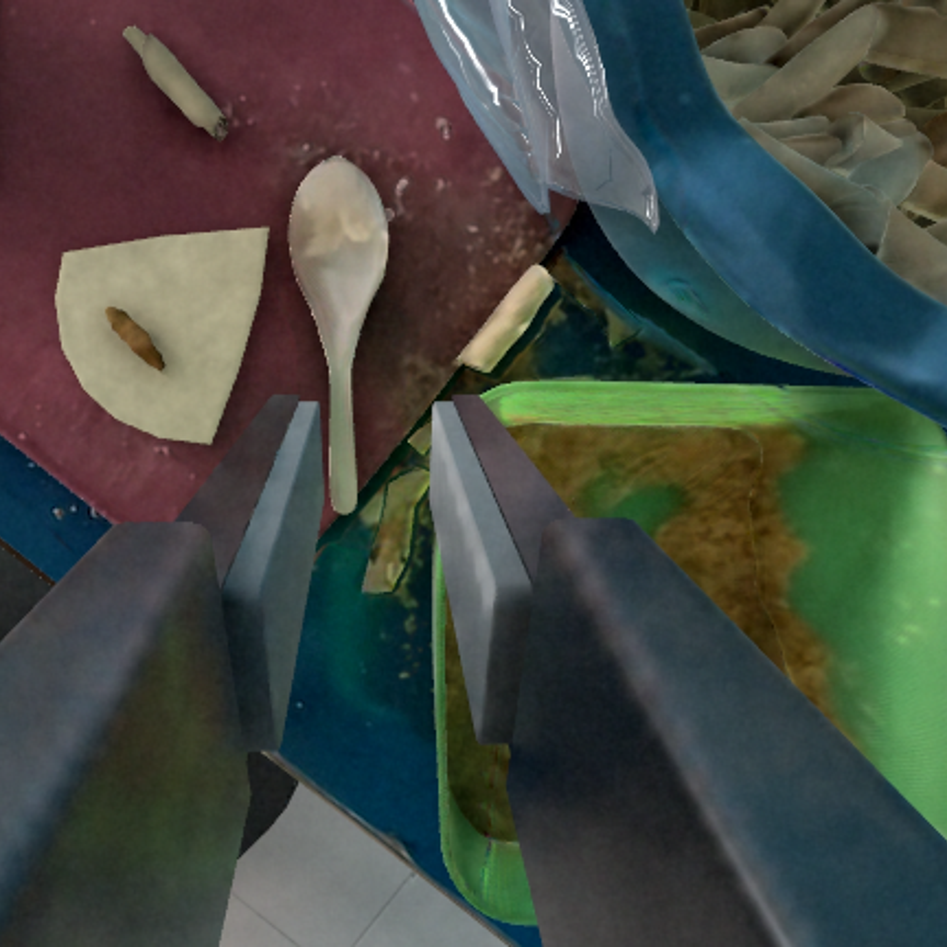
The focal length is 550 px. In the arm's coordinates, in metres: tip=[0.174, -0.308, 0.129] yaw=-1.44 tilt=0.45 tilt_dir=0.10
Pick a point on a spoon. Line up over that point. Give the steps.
Spoon: at (349, 202)
Going straight down, the gripper lands at: (372, 465)
Error right in the image ≈ -0.007 m
Error up in the image ≈ 0.085 m
Image right, in the arm's axes = (cos(yaw), sin(yaw)) = (cos(-1.44), sin(-1.44)) = (0.130, -0.991)
Image up, in the arm's axes = (-sin(yaw), cos(yaw)) = (0.991, 0.130)
Move = error right × image right + error up × image up = -0.007 × (0.130, -0.991) + 0.085 × (0.991, 0.130) = (0.083, 0.018) m
New position = tip + move = (0.174, -0.308) + (0.083, 0.018) = (0.257, -0.290) m
Distance to move = √(0.083² + 0.018²) = 0.085 m
Lined up before the move (within 0.02 m)? 0.085 ≥ 0.02, so no
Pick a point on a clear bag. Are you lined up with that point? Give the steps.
Clear bag: at (511, 82)
Going straight down, the gripper lands at: (372, 465)
Error right in the image ≈ 0.023 m
Error up in the image ≈ 0.061 m
Image right, in the arm's axes = (cos(yaw), sin(yaw)) = (cos(-1.44), sin(-1.44)) = (0.130, -0.991)
Image up, in the arm's axes = (-sin(yaw), cos(yaw)) = (0.991, 0.130)
Move = error right × image right + error up × image up = 0.023 × (0.130, -0.991) + 0.061 × (0.991, 0.130) = (0.063, -0.015) m
New position = tip + move = (0.174, -0.308) + (0.063, -0.015) = (0.237, -0.323) m
Distance to move = √(0.063² + (-0.015)²) = 0.065 m
Lined up (within 0.02 m)? 0.065 ≥ 0.02, so no
